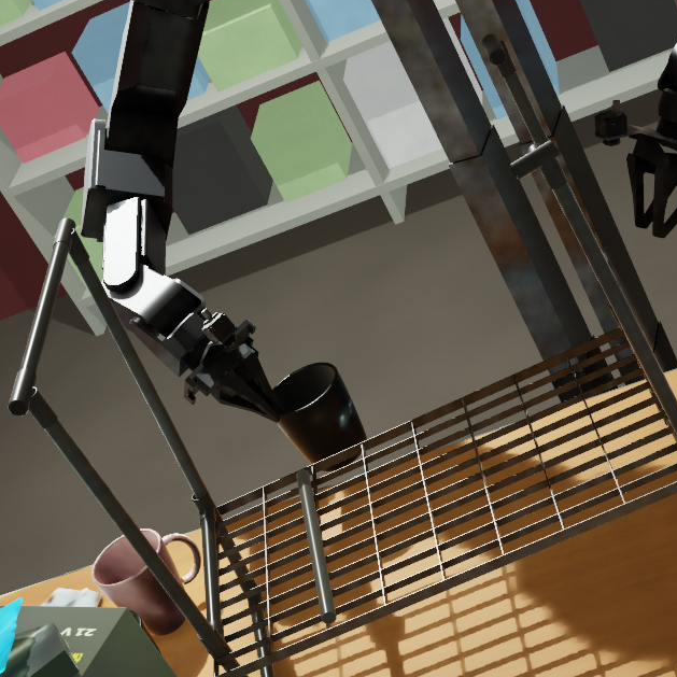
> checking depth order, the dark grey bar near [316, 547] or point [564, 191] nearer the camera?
point [564, 191]
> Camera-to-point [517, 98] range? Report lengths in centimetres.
~143 centimeters
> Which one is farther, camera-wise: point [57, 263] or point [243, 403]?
point [243, 403]
